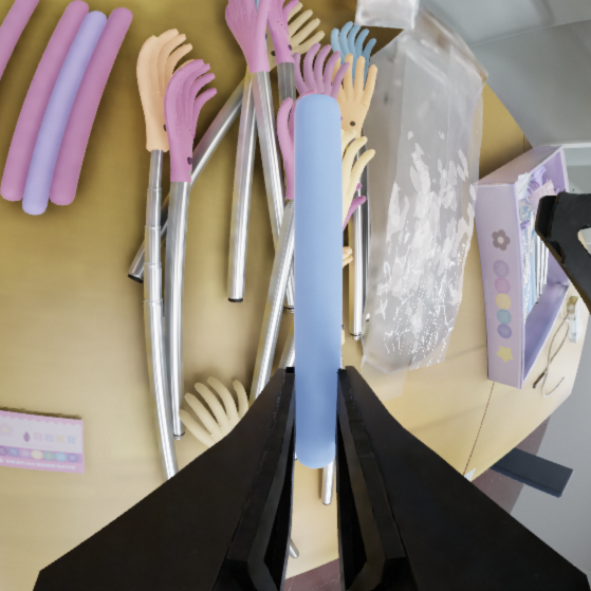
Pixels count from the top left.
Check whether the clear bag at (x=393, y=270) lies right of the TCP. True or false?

True.

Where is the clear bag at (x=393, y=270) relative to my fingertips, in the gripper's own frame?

Right by 5.6 centimetres, then down by 3.2 centimetres, then forward by 13.9 centimetres.

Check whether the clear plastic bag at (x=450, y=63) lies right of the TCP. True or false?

True.

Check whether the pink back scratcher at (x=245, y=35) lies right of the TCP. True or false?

False.

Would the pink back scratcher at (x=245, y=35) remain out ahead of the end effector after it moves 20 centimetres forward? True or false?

False.

